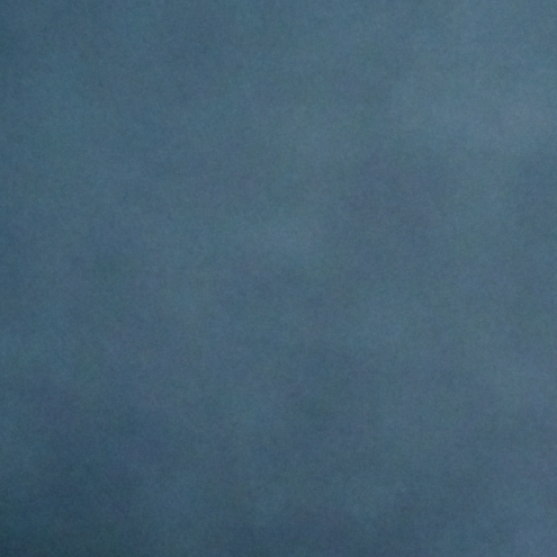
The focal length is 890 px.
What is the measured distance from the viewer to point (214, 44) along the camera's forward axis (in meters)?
0.107

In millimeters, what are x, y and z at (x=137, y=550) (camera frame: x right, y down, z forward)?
(-20, 39, 126)

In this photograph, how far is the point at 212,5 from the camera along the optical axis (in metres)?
0.106

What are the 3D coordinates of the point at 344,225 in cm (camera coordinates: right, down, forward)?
(0.8, -0.7, 11.2)

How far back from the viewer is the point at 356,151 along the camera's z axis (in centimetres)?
11.0

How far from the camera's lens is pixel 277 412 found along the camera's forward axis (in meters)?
0.119

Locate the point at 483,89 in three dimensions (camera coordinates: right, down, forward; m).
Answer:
(0.025, -0.023, 0.107)

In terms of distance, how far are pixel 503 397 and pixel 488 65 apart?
4.3 centimetres

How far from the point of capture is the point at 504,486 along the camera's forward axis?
12.0 cm

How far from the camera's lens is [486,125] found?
10.8 centimetres

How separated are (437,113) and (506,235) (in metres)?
0.018

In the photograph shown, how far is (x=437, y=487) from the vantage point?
12.1 cm

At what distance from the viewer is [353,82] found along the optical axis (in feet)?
0.353

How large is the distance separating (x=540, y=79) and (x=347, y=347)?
4.1 cm

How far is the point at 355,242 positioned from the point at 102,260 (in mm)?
32

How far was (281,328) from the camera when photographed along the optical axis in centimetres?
11.6
